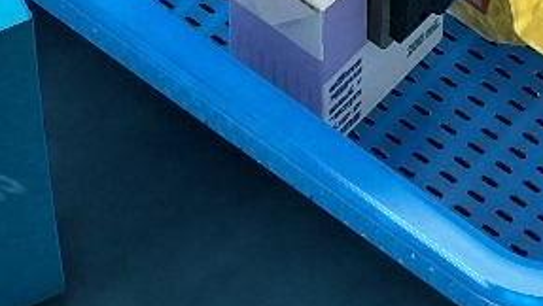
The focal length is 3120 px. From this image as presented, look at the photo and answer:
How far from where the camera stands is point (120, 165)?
106.8 cm

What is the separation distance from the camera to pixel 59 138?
1074 millimetres

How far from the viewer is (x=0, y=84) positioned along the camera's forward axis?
92.4cm

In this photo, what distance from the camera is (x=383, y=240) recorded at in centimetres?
102.0

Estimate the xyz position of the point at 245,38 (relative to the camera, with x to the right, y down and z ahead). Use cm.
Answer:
(-0.9, -3.8, 102.5)

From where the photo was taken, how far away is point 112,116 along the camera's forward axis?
3.539 feet

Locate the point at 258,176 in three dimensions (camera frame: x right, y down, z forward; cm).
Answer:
(-0.5, 0.8, 106.5)

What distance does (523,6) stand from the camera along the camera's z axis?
1.050m

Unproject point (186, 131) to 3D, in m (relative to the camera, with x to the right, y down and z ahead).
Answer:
(-0.029, -0.007, 1.075)

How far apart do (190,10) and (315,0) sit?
0.413 feet

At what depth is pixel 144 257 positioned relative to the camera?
1.049 metres

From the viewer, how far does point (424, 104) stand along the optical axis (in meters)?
1.074

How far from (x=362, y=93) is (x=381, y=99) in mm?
19

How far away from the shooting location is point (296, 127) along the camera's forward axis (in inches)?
37.35
